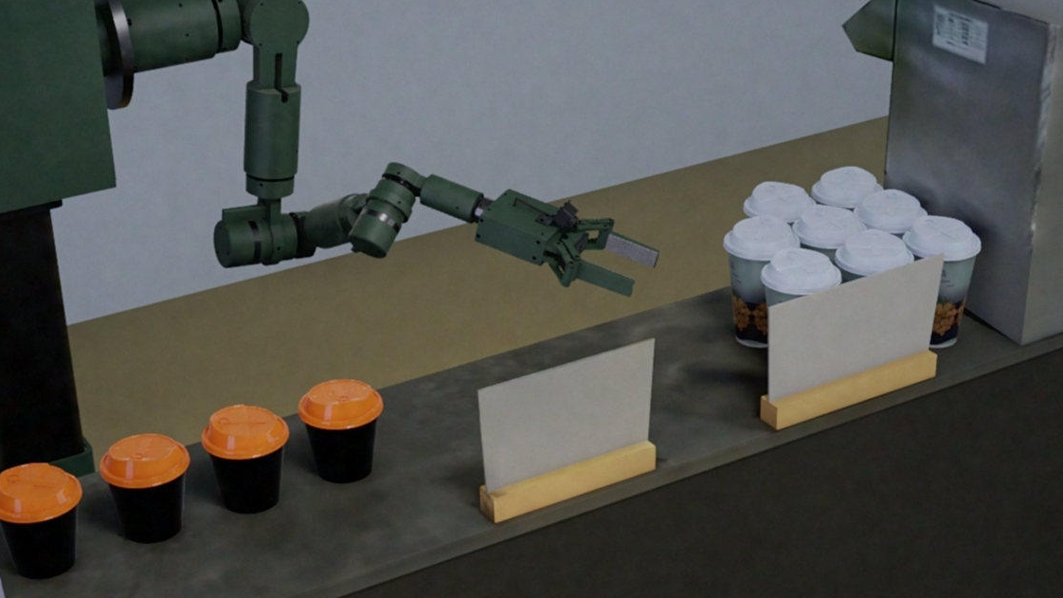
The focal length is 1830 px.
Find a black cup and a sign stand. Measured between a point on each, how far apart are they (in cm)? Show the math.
Black cup: at (333, 465), depth ≈ 202.2 cm
Sign stand: at (854, 348), depth ≈ 214.5 cm
Difference across the image ≈ 61.5 cm
Depth difference = 214.5 - 202.2 = 12.3 cm
Total distance = sqrt(difference across the image^2 + depth difference^2) = sqrt(61.5^2 + 12.3^2) = 62.7 cm
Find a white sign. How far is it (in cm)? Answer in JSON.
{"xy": [533, 453], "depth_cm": 196.2}
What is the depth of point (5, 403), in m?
2.483
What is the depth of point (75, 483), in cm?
189.1
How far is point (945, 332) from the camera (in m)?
2.264
